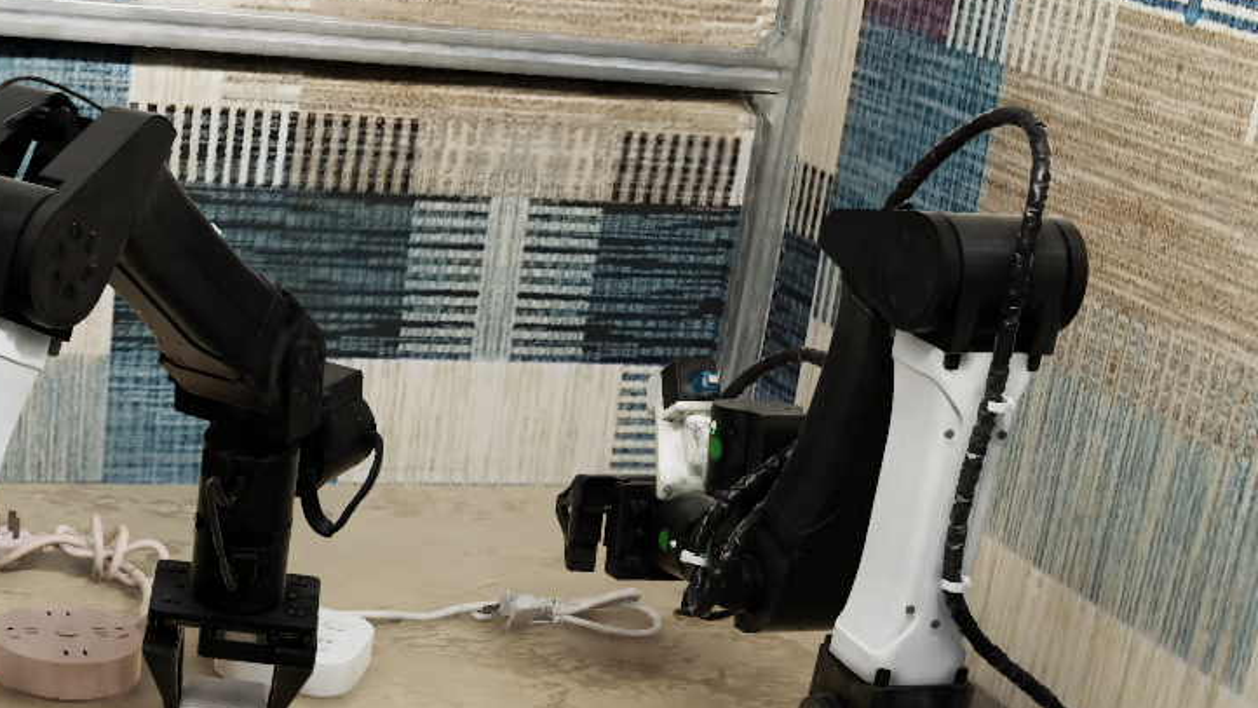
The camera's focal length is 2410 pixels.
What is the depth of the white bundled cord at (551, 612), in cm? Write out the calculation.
True span ≈ 14.5 cm
Opposite edges: (469, 612), (656, 612)
Apparent span = 656 - 469 = 187 px
Distance = focal length · true span / apparent span = 2410 · 14.5 / 187 = 186.9 cm
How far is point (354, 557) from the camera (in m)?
1.885
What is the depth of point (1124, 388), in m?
1.649
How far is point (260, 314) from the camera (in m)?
1.320
